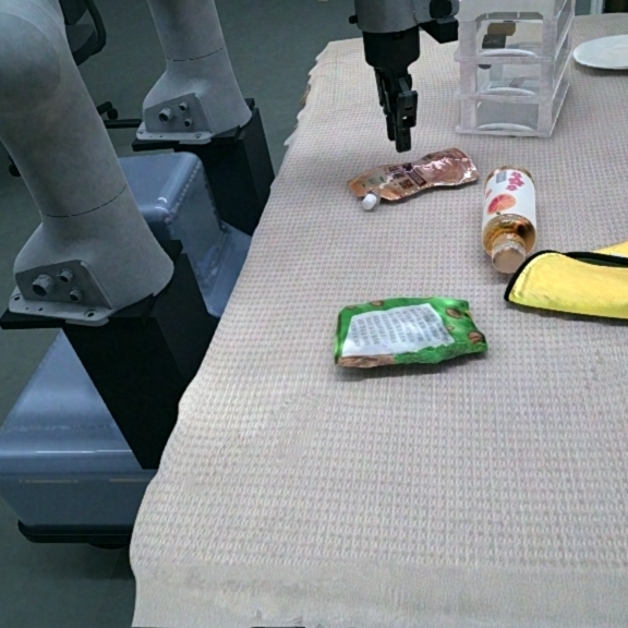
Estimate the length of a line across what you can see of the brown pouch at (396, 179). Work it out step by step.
Physical size ~ 18.9 cm
Endpoints: (352, 190), (472, 161)
Apparent size = sqrt((472 - 352)**2 + (190 - 161)**2) = 123 px
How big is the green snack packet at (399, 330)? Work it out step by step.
Physical size ~ 15.9 cm
Endpoints: (334, 335), (476, 326)
Apparent size = sqrt((476 - 334)**2 + (335 - 326)**2) = 142 px
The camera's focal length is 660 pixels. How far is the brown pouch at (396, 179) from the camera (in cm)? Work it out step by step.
Distance = focal length * physical size / apparent size = 660 * 18.9 / 123 = 101.4 cm
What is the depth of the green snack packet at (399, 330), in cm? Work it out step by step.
Distance = focal length * physical size / apparent size = 660 * 15.9 / 142 = 73.9 cm
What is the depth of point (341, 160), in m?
1.104
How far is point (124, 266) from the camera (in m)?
0.837
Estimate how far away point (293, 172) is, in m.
1.096
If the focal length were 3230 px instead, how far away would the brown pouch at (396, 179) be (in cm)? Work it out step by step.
Distance = focal length * physical size / apparent size = 3230 * 18.9 / 123 = 496.3 cm
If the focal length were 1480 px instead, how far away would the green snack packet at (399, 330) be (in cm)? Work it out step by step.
Distance = focal length * physical size / apparent size = 1480 * 15.9 / 142 = 165.7 cm
